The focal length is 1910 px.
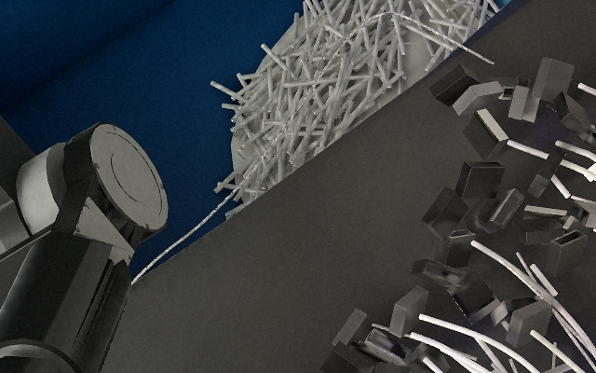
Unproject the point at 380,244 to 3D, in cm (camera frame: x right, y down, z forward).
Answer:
(5.8, 4.1, 135.3)

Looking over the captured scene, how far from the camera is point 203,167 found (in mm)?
1674

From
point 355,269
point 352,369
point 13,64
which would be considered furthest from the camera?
point 13,64

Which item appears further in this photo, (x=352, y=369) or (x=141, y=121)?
(x=141, y=121)

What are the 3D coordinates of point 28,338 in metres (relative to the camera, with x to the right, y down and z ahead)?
(-0.137, 0.077, 0.973)

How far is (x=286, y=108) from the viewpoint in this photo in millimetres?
1691

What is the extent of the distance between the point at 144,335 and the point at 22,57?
43.4 centimetres

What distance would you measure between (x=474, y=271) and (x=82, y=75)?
0.550 meters

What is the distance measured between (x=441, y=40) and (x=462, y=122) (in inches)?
11.79

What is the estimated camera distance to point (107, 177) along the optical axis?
1.146 m

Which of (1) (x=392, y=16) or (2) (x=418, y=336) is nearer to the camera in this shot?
(2) (x=418, y=336)

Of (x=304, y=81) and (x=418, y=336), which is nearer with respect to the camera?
(x=418, y=336)

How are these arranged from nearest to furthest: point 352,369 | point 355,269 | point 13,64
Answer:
point 352,369, point 355,269, point 13,64

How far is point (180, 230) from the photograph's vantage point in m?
1.640

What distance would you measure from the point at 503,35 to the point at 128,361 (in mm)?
388

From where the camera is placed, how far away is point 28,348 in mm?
977

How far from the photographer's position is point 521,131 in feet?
4.611

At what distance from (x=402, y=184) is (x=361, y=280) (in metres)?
0.085

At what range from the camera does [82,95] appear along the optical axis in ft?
5.608

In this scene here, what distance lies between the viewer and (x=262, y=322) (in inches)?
51.91

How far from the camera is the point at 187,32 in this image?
1.749 meters

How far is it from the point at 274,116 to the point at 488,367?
0.447 m

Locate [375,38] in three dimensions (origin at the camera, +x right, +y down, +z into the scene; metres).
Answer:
(0.070, -0.133, 1.716)
